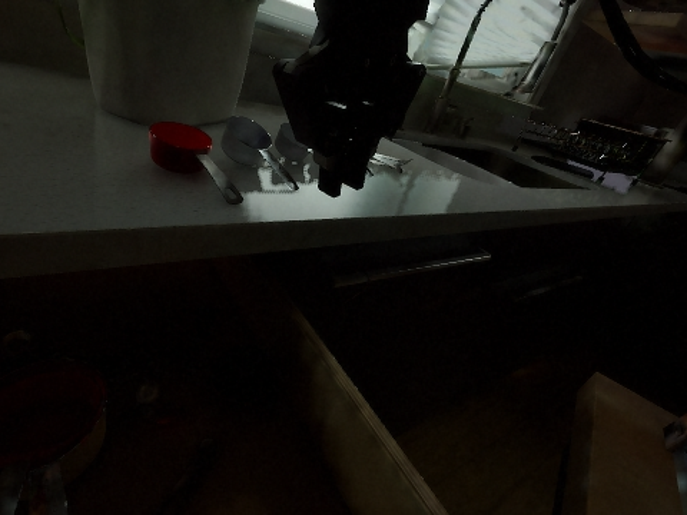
1. Tell me the distance between the camera and the dish rack near (631, 152).
Approximately 140.5 centimetres.
2. Tell me the distance between the camera and the cabinet door near (518, 328).
Approximately 114.6 centimetres.
3. Tell me the distance between the camera and the measuring cup near (37, 492).
Approximately 18.4 centimetres.
4. Tell me the distance between the camera and point (412, 105).
Approximately 117.0 centimetres.
5. Tell me the distance between the camera and point (394, 318).
Approximately 61.0 centimetres.
6. Tell me the distance between the camera and point (296, 221).
Approximately 33.6 centimetres.
7. So how far away from us is point (325, 292) in this picture?
The camera is 45.3 centimetres from point (325, 292).
8. Which is farther from the spot the photo was taken from, point (80, 439) or point (384, 372)?
Looks like point (384, 372).
